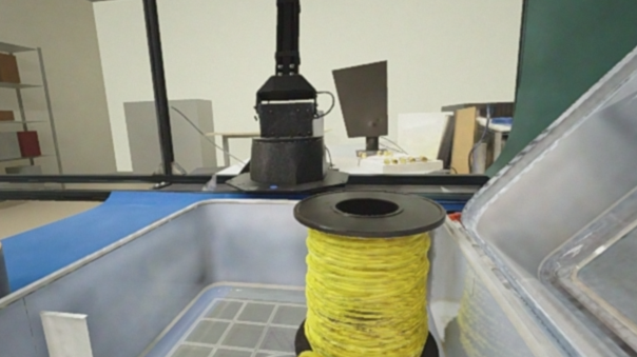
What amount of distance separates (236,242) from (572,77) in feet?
1.574

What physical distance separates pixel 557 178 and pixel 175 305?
255 mm

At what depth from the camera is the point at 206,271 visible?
0.238 meters

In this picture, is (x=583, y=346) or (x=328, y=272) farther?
(x=328, y=272)

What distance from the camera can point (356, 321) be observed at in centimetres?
14.8

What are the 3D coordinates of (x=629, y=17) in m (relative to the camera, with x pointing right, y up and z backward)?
(0.325, 0.169, -0.334)

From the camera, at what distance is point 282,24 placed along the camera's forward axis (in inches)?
22.54

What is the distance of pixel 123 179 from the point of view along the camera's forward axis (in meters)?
0.739

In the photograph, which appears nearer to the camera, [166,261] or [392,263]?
[392,263]

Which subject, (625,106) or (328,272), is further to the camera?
(625,106)

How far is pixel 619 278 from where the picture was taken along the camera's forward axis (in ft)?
0.551

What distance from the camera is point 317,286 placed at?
6.27 inches

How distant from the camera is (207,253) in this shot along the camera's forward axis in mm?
237

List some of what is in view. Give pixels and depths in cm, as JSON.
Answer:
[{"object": "computer monitor", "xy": [355, 87], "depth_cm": 129.7}]

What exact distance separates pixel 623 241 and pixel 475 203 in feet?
0.252

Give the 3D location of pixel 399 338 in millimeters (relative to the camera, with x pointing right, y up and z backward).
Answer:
(38, -76, -151)

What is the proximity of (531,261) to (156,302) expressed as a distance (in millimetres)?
234

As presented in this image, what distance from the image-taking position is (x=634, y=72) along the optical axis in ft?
0.608
